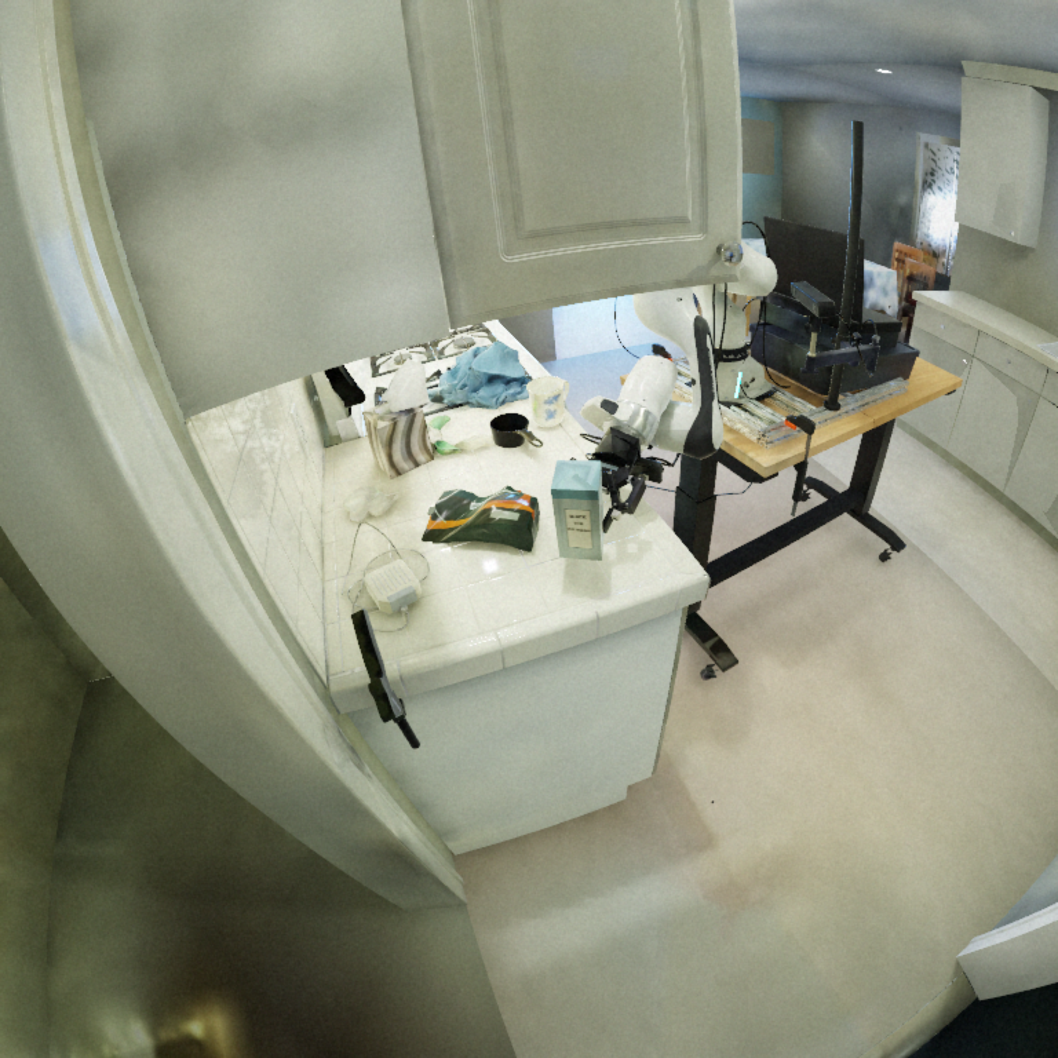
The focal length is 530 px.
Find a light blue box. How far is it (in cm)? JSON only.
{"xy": [573, 485], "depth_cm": 75.3}
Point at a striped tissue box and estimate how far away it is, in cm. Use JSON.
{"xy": [413, 449], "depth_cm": 115.0}
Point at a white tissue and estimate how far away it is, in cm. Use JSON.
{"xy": [411, 386], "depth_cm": 112.2}
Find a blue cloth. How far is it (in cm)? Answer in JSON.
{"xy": [492, 365], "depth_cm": 137.8}
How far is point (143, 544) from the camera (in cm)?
35.9
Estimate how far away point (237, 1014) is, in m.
0.89
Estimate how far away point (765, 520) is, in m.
2.29
